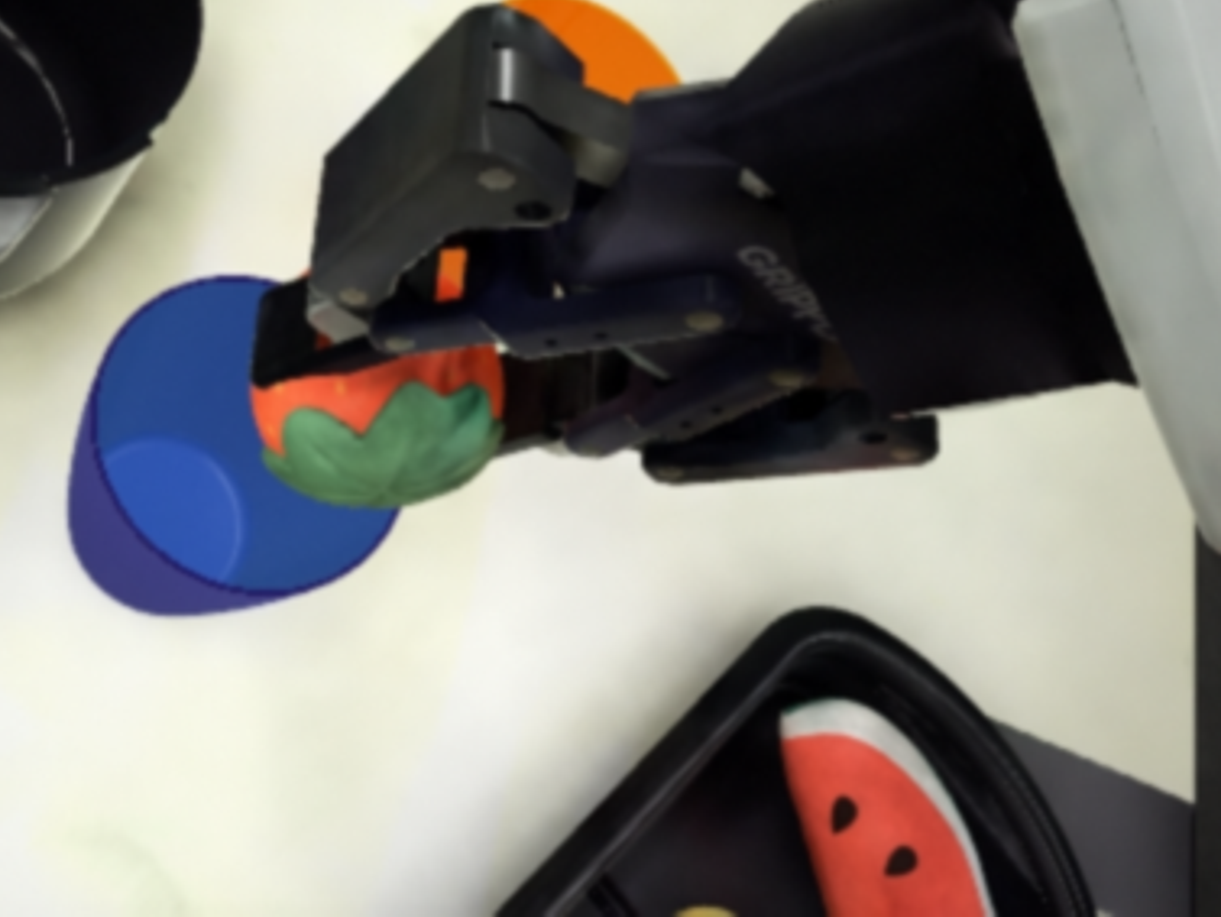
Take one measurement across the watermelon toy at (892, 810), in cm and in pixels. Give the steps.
Actual span ≈ 4.2 cm
Edge pixels: (803, 838), (948, 793)
Span in the image = √((948 − 803)² + (838 − 793)²) = 152 px
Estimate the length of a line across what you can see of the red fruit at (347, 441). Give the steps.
Actual span ≈ 4.9 cm
Edge pixels: (262, 459), (501, 411)
Span in the image = √((501 − 262)² + (459 − 411)²) = 244 px
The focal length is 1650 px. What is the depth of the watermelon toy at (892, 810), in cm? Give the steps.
Depth = focal length × actual span ÷ span in the image = 1650 × 4.2 ÷ 152 = 45.6 cm
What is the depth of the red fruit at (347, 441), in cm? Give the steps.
Depth = focal length × actual span ÷ span in the image = 1650 × 4.9 ÷ 244 = 33.1 cm
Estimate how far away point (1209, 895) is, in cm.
163.2
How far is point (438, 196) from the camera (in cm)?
24.8
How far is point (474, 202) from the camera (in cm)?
24.9
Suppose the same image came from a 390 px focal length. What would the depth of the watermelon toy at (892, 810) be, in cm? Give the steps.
Depth = focal length × actual span ÷ span in the image = 390 × 4.2 ÷ 152 = 10.8 cm
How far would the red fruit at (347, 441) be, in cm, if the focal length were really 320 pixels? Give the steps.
Depth = focal length × actual span ÷ span in the image = 320 × 4.9 ÷ 244 = 6.4 cm
